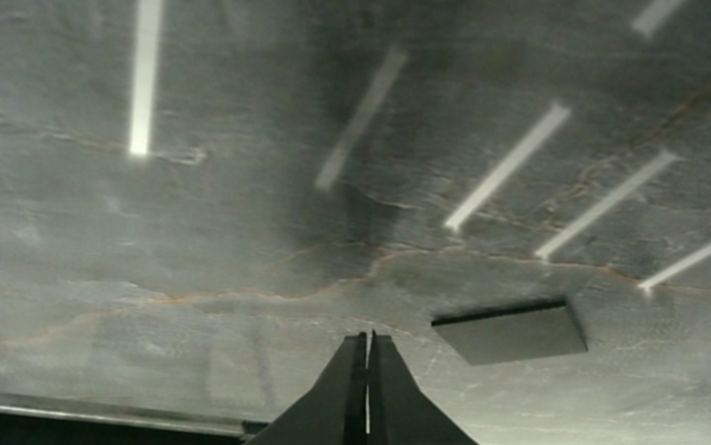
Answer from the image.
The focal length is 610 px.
(1) From where this photo was taken, how far away is the small dark grey tile @ (545, 327)? Answer in m.
Solution: Somewhere near 0.163 m.
(2) depth from camera for pixel (600, 338)
Answer in m.
Solution: Roughly 0.176 m.
(3) Check if pixel (683, 177) is closer to camera than pixel (426, 263). (yes/no)
Solution: Yes.
(4) Distance from pixel (596, 14) to the small dark grey tile @ (545, 327)? Answer in m.
Solution: My estimate is 0.104 m.
(5) Pixel (259, 103) is how far from the camera? Answer in m.
Solution: It's 0.096 m away.
